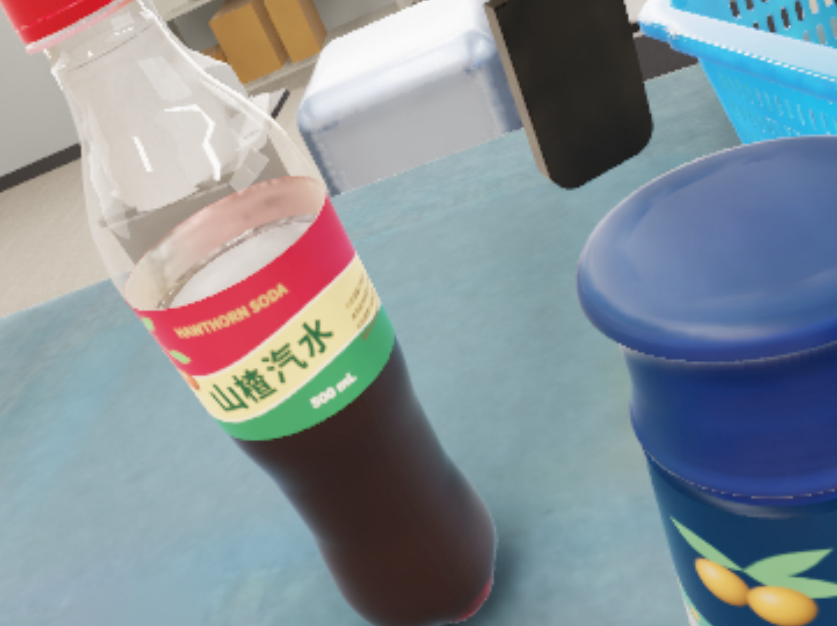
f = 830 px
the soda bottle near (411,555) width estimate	59 mm.
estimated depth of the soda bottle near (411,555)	272 mm.
